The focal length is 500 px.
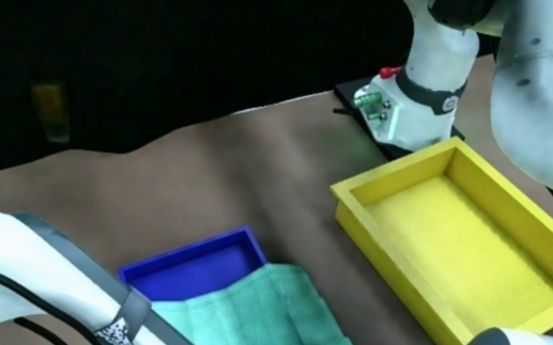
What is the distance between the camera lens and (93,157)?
98.7cm

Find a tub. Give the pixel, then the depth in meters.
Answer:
(503,264), 0.878 meters

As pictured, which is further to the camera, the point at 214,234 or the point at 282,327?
the point at 214,234

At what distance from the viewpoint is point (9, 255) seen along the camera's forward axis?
0.28 metres

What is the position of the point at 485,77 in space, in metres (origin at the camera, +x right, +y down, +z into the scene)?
(0.500, -0.229, 1.255)

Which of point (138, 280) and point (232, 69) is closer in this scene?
point (138, 280)

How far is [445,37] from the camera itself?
85.9 centimetres

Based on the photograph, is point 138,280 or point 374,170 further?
point 374,170

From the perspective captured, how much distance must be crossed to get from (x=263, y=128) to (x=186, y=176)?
209 millimetres

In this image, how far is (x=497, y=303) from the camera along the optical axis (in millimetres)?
825

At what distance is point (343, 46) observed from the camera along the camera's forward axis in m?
1.10

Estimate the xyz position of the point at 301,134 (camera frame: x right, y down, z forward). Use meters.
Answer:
(0.051, -0.081, 1.074)

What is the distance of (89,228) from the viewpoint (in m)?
0.87

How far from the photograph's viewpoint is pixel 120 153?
3.271ft

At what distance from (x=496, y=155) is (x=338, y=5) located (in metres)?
0.45

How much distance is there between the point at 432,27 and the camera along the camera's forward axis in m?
0.85

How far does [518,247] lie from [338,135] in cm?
39.7

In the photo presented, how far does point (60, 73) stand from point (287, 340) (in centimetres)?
59.0
